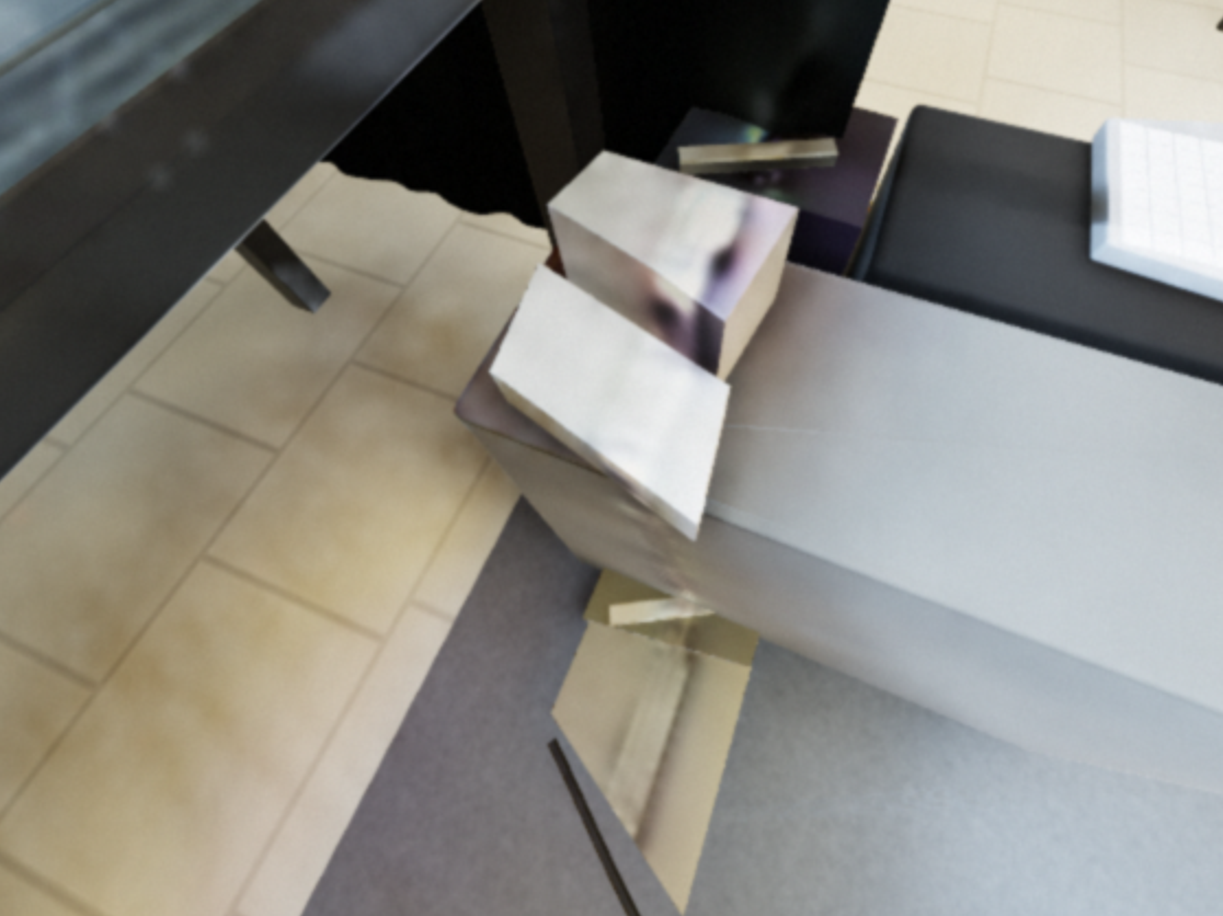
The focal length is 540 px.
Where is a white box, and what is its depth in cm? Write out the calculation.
Position in the image: (636, 404)
Endpoints: (508, 328), (712, 464)
Apparent size = √((712 - 508)² + (464 - 328)²) = 245 px
Actual size ≈ 14.0 cm
Distance from the camera = focal length × actual size / apparent size = 540 × 14.0 / 245 = 30.9 cm
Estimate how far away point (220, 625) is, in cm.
73.6
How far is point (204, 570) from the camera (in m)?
0.770
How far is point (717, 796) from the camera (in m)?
0.646
